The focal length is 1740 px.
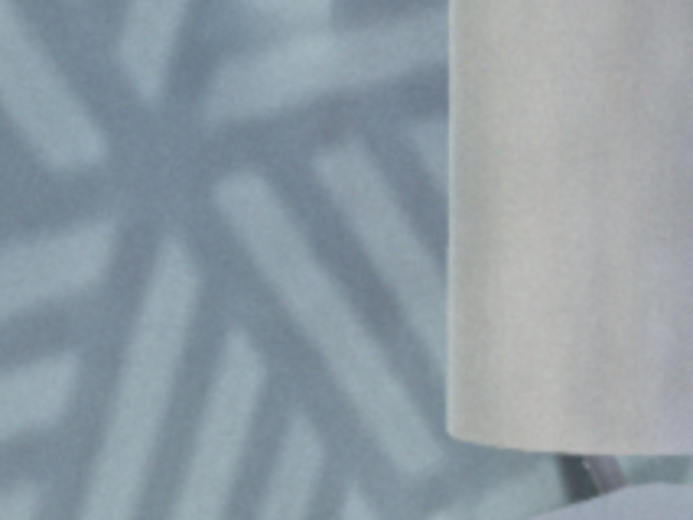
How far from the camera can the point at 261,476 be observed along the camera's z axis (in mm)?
162

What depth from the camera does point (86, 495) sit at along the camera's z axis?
148mm

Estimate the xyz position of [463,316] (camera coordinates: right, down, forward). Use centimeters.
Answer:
(0.5, 0.3, 7.8)

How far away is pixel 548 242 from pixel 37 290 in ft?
0.244

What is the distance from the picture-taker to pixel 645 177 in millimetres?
74

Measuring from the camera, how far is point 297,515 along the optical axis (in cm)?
16.6

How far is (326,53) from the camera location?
0.158 m

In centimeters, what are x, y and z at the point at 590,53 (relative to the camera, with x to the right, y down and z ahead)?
(1.0, -0.8, 7.4)

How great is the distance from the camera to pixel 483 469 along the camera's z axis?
0.183 meters

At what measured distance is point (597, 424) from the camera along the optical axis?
74 millimetres

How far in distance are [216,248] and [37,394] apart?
0.021m

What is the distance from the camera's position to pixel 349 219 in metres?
0.163

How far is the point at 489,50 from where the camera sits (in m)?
0.076

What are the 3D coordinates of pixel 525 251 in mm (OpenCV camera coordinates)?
(7, 0, 75)
